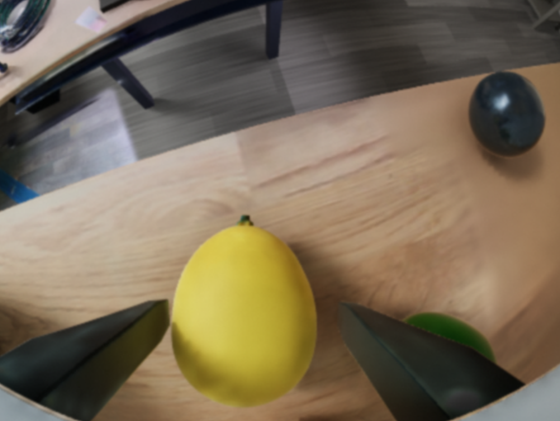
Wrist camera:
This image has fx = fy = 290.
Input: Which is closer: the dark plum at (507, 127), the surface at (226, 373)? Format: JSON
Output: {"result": "surface at (226, 373)"}
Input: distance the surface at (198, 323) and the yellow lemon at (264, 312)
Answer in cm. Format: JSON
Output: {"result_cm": 2.5}
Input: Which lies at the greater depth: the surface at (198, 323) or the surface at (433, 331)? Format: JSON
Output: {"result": "surface at (433, 331)"}
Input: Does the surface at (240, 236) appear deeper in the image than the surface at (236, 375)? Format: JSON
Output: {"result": true}
